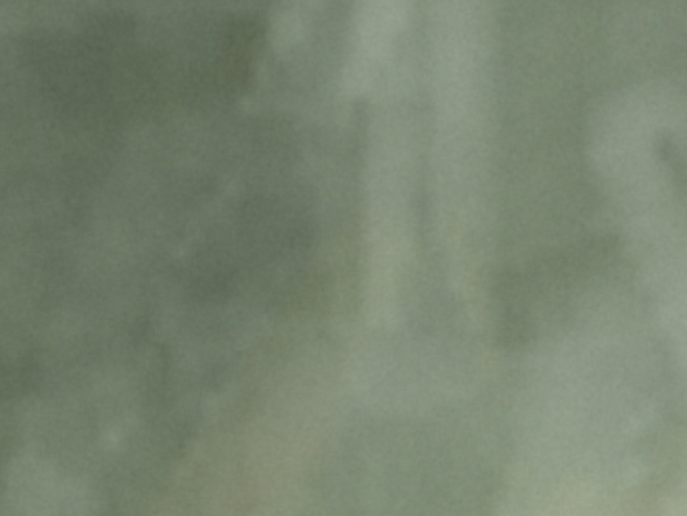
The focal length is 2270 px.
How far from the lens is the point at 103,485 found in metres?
0.10

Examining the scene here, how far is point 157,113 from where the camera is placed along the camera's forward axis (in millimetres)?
96

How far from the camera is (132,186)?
0.315 ft

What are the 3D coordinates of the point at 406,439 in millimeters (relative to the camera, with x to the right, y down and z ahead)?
(3, 9, 118)

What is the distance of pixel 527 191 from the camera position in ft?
0.40

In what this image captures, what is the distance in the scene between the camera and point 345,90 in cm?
10.6

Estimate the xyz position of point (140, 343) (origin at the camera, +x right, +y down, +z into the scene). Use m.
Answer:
(-0.009, 0.004, 0.099)

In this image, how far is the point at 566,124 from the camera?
123 millimetres

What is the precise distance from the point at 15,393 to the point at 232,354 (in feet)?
0.04

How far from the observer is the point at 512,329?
124 millimetres

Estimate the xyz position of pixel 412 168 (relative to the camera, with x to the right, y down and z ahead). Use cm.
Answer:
(0.3, -0.4, 11.2)

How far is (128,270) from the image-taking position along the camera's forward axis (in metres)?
0.10

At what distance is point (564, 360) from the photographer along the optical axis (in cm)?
12.9
